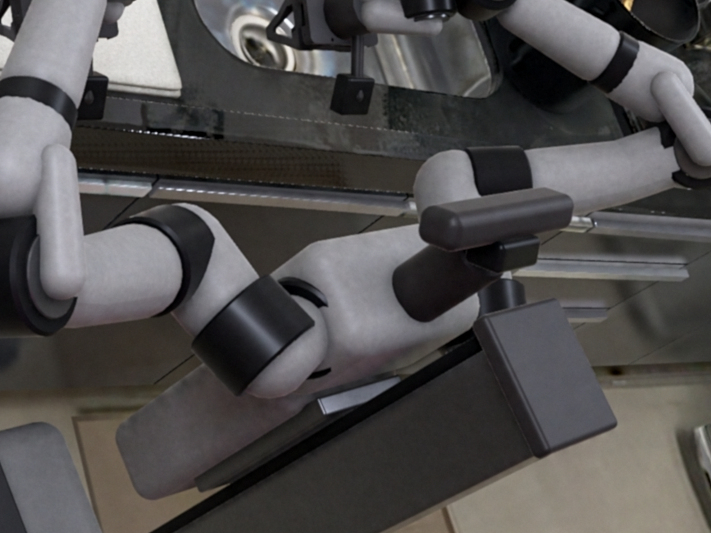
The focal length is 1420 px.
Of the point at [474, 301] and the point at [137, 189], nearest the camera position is the point at [474, 301].
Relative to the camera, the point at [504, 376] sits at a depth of 1.2 m.
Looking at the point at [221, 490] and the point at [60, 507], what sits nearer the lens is the point at [221, 490].
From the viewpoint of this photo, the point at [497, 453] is 1.2 m away.
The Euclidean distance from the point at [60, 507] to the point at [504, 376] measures 1.1 m.
